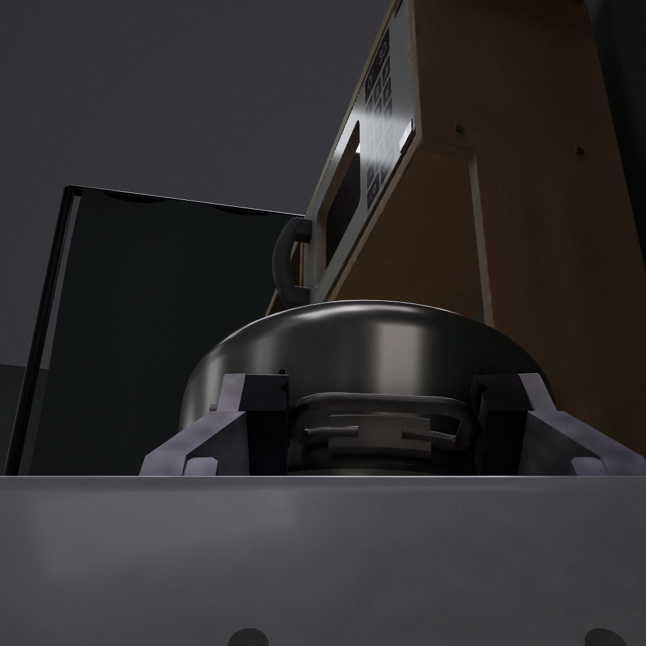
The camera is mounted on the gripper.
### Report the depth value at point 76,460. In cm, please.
about 135.7 centimeters

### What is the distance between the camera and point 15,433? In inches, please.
about 53.6 inches

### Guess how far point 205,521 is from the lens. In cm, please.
about 11.6 centimeters

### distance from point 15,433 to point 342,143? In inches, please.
about 39.4 inches

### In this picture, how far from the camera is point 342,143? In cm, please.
about 60.4 centimeters

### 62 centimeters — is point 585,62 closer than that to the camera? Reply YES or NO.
YES

